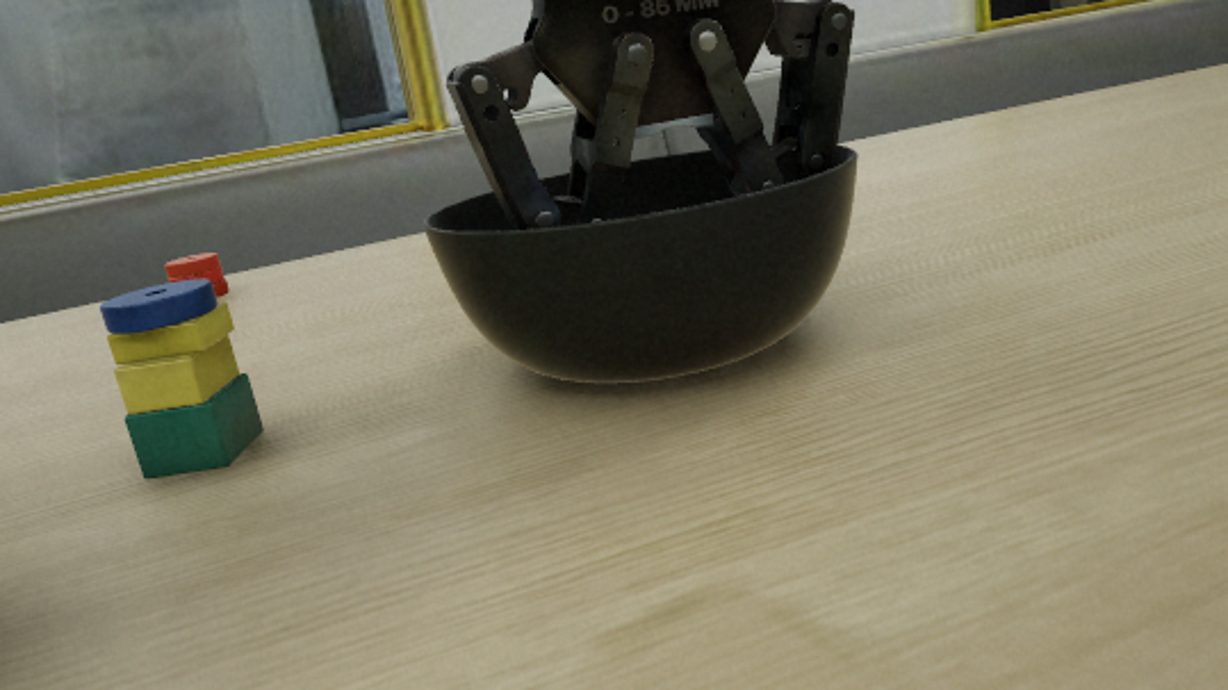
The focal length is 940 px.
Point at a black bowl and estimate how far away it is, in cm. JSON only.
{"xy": [614, 285], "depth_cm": 30.0}
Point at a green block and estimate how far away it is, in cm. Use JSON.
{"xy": [210, 440], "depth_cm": 32.8}
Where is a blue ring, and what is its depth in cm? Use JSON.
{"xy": [158, 313], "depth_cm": 31.6}
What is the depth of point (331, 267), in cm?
72.8
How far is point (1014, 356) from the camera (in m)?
0.311
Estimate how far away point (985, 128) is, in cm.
88.5
